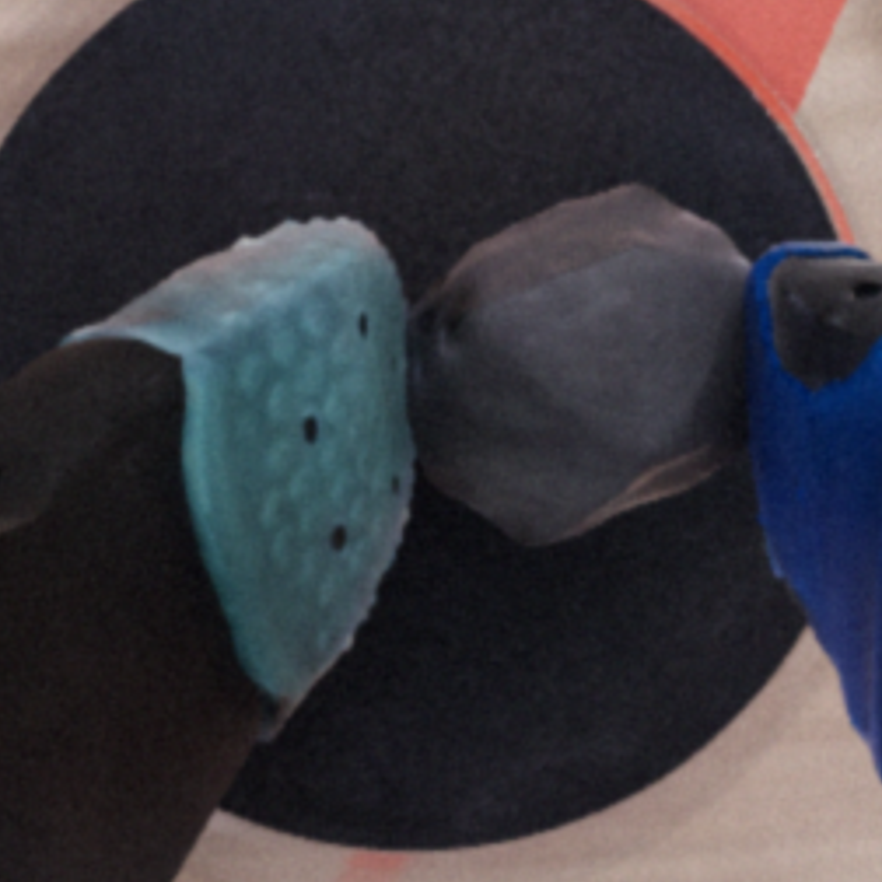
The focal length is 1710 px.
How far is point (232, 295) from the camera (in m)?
0.094
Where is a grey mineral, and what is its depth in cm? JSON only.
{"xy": [554, 425], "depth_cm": 11.0}
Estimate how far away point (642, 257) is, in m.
0.107
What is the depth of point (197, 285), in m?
0.096
